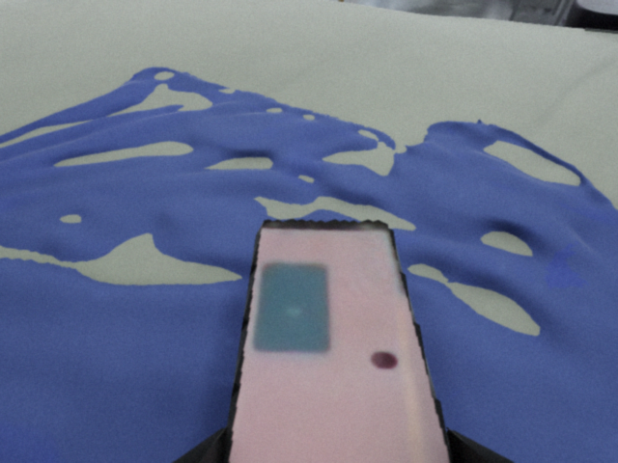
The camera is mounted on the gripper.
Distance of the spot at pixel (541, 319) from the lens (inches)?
Depth: 8.2 inches.

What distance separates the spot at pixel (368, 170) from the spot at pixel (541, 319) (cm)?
I get 19.2 centimetres.

